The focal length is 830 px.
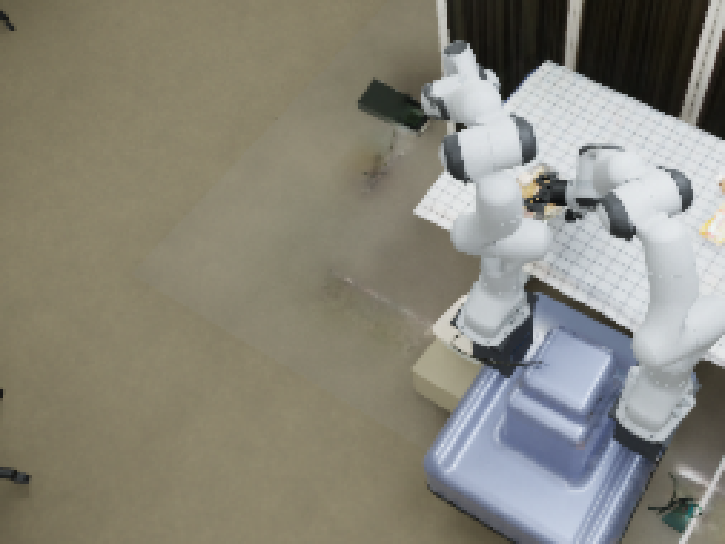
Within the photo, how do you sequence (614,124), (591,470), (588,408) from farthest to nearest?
(614,124)
(591,470)
(588,408)

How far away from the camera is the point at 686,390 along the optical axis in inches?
80.63

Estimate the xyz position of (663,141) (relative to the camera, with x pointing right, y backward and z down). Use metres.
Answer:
(0.971, -2.570, -0.419)

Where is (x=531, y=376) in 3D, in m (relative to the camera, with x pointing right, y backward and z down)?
(0.456, -2.207, 0.281)

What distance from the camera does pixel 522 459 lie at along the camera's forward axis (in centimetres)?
248.1

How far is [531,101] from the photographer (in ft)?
8.96

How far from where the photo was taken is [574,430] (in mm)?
2190

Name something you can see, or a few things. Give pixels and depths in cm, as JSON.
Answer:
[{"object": "dark rectangular block", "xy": [391, 107], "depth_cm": 371.3}]

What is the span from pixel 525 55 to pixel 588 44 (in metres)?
0.25

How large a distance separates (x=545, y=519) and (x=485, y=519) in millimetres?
237

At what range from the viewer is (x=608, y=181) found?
1.84 metres

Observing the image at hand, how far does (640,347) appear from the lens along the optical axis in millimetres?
1837

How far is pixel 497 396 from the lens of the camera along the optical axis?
259.8 centimetres

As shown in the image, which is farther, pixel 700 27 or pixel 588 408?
pixel 700 27

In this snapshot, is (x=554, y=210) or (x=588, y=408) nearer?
(x=588, y=408)

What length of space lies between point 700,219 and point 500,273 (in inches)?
28.91

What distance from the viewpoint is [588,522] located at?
2.36 m

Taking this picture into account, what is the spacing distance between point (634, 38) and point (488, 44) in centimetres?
54.2
